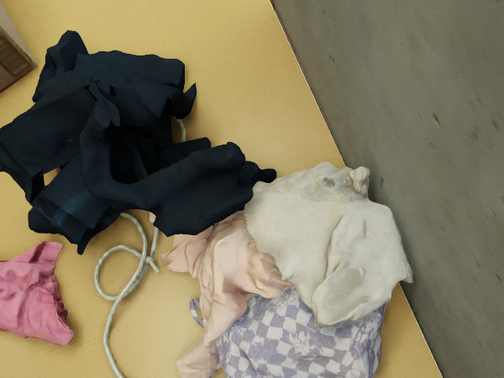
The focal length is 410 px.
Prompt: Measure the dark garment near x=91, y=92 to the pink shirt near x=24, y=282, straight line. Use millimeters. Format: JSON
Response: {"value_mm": 303}

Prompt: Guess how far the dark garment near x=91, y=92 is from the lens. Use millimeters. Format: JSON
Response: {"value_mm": 481}

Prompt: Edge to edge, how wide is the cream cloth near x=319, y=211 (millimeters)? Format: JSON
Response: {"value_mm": 147}

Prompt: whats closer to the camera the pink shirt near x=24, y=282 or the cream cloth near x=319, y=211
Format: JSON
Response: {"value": "cream cloth"}

